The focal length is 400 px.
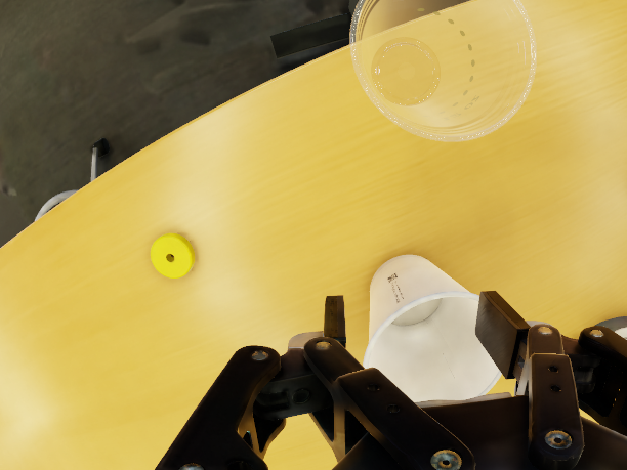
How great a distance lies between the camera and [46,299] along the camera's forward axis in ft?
1.104

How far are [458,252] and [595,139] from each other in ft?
0.527

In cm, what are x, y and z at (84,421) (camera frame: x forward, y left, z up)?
(38.0, 27.1, -21.8)

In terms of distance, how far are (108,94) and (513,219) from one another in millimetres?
1389

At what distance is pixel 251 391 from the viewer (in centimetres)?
9.7

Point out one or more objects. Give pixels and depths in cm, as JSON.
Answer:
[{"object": "clear plastic cup", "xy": [458, 46], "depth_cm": 23.0}, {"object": "yellow disc", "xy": [179, 245], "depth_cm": 30.3}]

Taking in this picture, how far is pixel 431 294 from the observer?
0.665ft

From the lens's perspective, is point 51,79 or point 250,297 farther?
point 51,79

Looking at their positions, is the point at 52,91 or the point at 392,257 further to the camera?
the point at 52,91

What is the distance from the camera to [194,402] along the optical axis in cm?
35.9

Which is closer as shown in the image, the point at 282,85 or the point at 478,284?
the point at 282,85

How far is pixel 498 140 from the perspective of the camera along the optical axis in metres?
0.281

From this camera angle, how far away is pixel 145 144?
1282mm

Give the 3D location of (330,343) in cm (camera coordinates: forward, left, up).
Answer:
(11.9, -0.5, -3.3)

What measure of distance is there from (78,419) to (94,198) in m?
0.274

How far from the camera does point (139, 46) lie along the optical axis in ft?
3.893

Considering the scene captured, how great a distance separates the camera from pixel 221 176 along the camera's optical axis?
0.297 meters

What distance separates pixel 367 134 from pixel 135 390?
331mm
